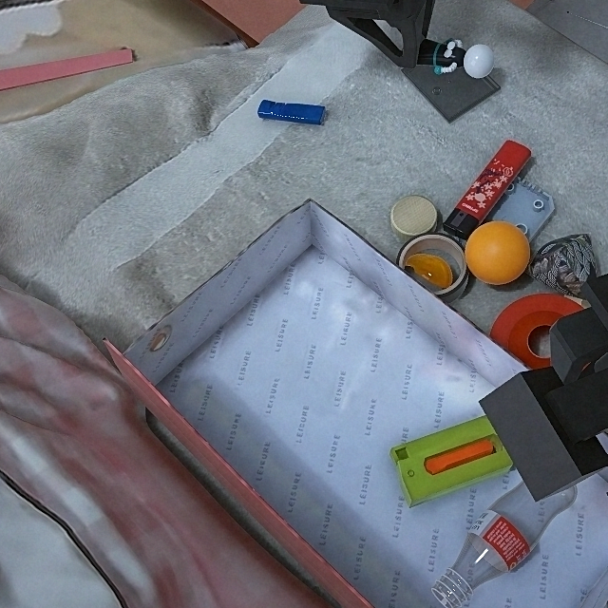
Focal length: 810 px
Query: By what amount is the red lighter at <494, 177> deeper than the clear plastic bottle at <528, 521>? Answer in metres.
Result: 0.111 m
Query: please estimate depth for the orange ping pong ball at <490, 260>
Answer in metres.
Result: 0.511 m
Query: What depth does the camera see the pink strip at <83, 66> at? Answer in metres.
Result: 0.692 m
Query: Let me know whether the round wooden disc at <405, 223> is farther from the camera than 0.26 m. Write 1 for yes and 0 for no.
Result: 1
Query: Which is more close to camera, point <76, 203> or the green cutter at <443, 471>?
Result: the green cutter at <443, 471>
